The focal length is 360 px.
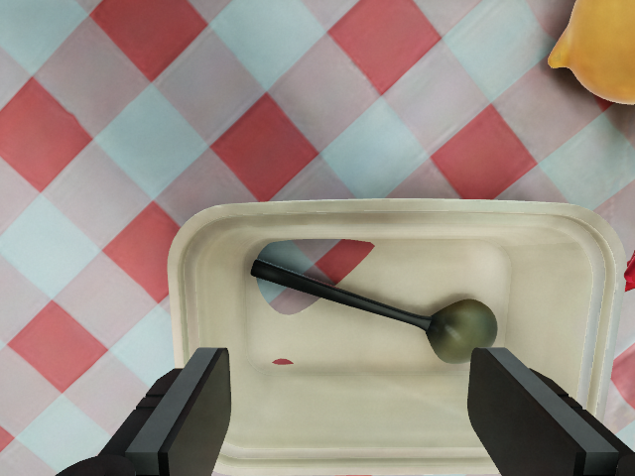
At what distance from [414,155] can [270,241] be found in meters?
0.086

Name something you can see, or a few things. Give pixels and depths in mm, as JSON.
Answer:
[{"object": "spoon", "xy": [466, 320], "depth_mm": 184}]

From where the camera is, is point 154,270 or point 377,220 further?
point 154,270

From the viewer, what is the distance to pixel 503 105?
0.588 ft

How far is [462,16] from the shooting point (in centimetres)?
17.1

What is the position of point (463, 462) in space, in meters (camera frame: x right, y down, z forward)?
(0.064, 0.099, 0.160)

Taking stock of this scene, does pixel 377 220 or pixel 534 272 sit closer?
pixel 377 220

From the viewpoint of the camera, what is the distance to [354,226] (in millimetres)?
149

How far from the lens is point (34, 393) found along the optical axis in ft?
0.680

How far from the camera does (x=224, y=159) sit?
185mm

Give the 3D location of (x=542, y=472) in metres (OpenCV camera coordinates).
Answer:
(0.040, 0.042, 0.064)

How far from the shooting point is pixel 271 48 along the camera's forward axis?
6.92 inches

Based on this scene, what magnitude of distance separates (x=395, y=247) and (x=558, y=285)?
7.5 centimetres

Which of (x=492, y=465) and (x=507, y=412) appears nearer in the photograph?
(x=507, y=412)

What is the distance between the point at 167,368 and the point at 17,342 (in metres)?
0.084

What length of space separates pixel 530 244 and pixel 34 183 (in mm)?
245

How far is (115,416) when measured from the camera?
0.692 ft

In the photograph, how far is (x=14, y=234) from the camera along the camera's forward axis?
18.9 centimetres
